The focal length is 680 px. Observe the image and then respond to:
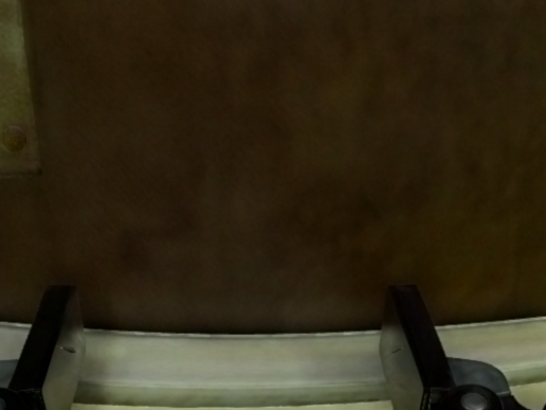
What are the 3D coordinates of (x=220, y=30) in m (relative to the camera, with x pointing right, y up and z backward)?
(-0.012, 0.041, -0.157)

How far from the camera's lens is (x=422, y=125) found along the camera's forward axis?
16.7cm

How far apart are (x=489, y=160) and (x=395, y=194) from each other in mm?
26

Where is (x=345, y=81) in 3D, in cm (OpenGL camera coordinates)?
(1.8, 3.0, -16.2)

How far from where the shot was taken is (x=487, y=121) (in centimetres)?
16.7

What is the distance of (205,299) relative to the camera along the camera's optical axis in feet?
0.588

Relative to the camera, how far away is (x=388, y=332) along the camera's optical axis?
15.8 centimetres

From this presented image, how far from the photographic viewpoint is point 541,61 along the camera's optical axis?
16.3cm

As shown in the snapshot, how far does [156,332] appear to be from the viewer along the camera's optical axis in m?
0.182

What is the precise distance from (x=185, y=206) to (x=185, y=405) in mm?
50

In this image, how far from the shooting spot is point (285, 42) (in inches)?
6.24

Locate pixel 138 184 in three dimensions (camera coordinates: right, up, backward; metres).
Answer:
(-0.034, 0.005, -0.168)

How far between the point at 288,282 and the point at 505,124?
0.069 meters

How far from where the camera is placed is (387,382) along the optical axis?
0.157 metres

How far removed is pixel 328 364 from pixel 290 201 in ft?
0.140

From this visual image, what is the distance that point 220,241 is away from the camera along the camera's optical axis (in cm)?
17.4
